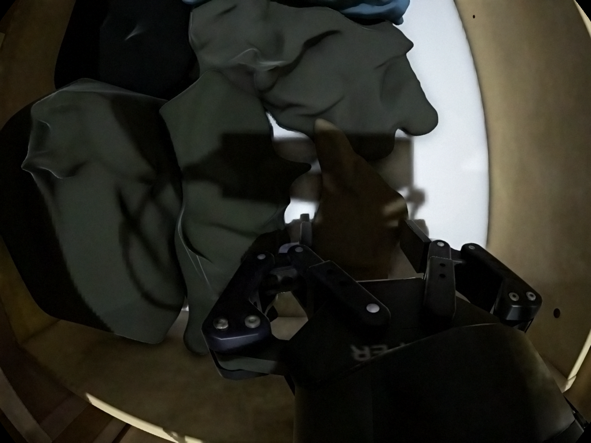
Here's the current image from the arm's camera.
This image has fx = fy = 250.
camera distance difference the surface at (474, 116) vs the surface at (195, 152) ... 1 inch
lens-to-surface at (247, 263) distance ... 4 inches
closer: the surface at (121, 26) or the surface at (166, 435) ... the surface at (166, 435)
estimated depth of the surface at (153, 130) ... 5 inches
